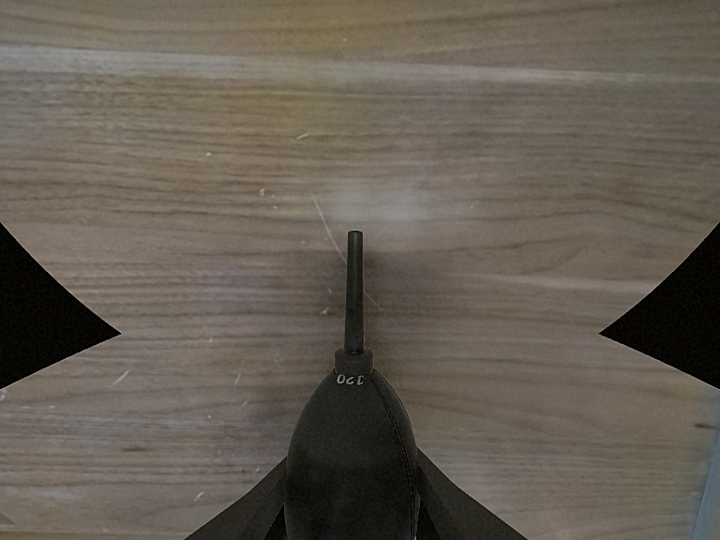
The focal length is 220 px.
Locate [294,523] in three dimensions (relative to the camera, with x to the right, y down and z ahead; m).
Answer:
(-0.021, 0.081, 0.071)

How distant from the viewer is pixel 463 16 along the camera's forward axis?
0.112m

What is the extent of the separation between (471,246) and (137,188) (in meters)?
0.184

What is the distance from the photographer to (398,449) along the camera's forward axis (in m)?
0.075

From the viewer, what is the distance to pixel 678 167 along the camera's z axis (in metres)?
0.119

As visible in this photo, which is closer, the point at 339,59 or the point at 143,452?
the point at 339,59

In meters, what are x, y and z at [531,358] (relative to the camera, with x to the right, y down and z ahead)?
(0.100, 0.052, 0.131)

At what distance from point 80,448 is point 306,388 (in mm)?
146

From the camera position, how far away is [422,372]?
0.132 m

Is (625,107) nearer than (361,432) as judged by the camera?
No

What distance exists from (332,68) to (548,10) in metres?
0.111

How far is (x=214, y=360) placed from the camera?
13.2cm

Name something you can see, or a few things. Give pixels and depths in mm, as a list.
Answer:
- black air blower (340, 473): 68 mm

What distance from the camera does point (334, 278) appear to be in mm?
126

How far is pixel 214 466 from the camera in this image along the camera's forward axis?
0.139 meters

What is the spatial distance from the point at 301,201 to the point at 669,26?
20.5cm

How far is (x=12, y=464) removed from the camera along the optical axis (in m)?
0.139
